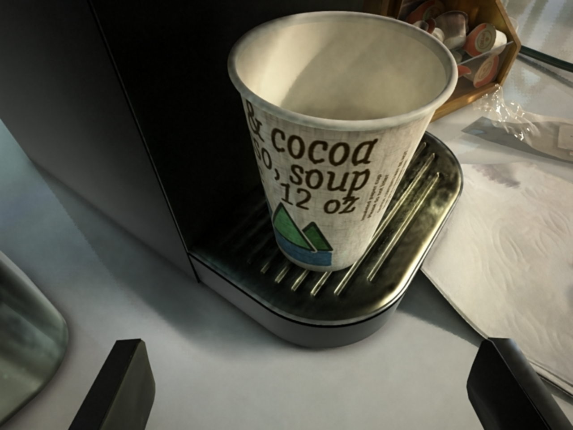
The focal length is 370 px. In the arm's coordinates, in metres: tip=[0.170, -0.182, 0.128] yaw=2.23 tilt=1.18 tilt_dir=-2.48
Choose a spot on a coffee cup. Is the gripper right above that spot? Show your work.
Coffee cup: pixel (336, 161)
Going straight down, the gripper lands at: (300, 419)
Offset right in the image ≈ 0.011 m
Offset up in the image ≈ 0.057 m
Image right, in the arm's axes = (cos(yaw), sin(yaw)) = (cos(2.23), sin(2.23)) = (-0.612, 0.790)
Image up, in the arm's axes = (-sin(yaw), cos(yaw)) = (-0.790, -0.612)
Move = offset right * image right + offset up * image up = 0.011 * (-0.612, 0.790) + 0.057 * (-0.790, -0.612) = (-0.052, -0.026) m
New position = tip + move = (0.170, -0.182) + (-0.052, -0.026) = (0.118, -0.208) m
Distance to move = sqrt((-0.052)^2 + (-0.026)^2) = 0.058 m
Lined up (within 0.02 m)? 0.058 >= 0.02, so no
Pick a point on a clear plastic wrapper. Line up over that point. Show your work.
Clear plastic wrapper: pixel (511, 129)
Going straight down, the gripper lands at: (300, 419)
Offset right in the image ≈ 0.199 m
Offset up in the image ≈ 0.232 m
Image right, in the arm's axes = (cos(yaw), sin(yaw)) = (cos(2.23), sin(2.23)) = (-0.612, 0.790)
Image up, in the arm's axes = (-sin(yaw), cos(yaw)) = (-0.790, -0.612)
Move = offset right * image right + offset up * image up = 0.199 * (-0.612, 0.790) + 0.232 * (-0.790, -0.612) = (-0.305, 0.015) m
New position = tip + move = (0.170, -0.182) + (-0.305, 0.015) = (-0.135, -0.167) m
Distance to move = sqrt((-0.305)^2 + 0.015^2) = 0.305 m
Lined up before moving (within 0.02 m)? 0.305 >= 0.02, so no
